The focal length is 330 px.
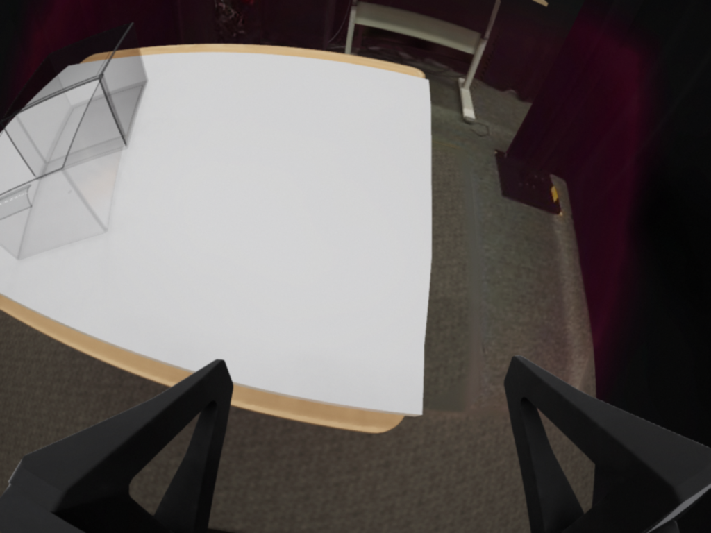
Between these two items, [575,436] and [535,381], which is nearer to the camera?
[575,436]

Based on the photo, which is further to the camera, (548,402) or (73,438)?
(548,402)

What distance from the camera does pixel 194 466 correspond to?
8.2 centimetres

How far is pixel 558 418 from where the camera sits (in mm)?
70

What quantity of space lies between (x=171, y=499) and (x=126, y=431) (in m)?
0.041

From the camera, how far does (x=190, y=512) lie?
0.236 feet

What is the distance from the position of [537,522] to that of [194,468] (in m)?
0.108

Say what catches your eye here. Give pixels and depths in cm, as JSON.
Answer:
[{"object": "clear plastic case", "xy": [123, 96], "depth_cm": 30.7}]

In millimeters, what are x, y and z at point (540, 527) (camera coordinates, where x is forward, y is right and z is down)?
(66, 55, 78)

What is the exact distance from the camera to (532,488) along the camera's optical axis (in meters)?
0.076

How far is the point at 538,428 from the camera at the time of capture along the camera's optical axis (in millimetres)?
86

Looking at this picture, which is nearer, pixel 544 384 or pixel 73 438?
pixel 73 438

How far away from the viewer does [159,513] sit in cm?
7.0

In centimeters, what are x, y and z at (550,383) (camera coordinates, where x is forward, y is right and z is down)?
(7.7, 5.4, 3.3)

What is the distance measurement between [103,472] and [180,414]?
0.032 metres

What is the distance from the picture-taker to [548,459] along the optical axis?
3.11 inches

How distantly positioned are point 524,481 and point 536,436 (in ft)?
0.053

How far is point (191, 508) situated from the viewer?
7.3 cm
